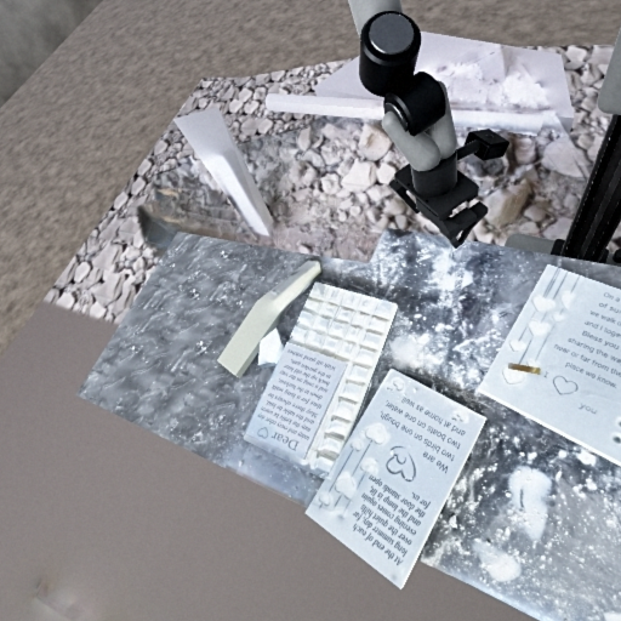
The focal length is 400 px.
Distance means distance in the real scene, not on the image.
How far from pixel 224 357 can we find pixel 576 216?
0.95 metres

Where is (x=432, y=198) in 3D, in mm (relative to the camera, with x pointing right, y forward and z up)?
(160, 511, 144)

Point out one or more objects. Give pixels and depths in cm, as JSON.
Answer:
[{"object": "large rectangular board", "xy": [600, 339], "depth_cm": 55.2}, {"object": "white plaque", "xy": [301, 414], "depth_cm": 63.6}]

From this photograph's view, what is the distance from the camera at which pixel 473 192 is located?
0.49 metres

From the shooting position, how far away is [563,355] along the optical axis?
559 millimetres

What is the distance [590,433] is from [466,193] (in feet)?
1.18

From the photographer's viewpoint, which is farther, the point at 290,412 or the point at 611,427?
the point at 290,412

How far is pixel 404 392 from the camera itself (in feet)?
1.99

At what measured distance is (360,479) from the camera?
0.57 meters

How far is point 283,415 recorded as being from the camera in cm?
64.5

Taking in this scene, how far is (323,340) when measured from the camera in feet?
2.27

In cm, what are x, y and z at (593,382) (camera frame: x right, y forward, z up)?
(39.8, 53.1, -10.3)

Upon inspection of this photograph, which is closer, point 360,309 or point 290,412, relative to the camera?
point 290,412

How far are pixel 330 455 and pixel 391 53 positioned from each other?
1.703 ft

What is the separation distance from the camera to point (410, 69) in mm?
429

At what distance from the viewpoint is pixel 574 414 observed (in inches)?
20.55

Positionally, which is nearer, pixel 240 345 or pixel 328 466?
pixel 328 466

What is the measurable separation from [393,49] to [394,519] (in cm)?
56.5
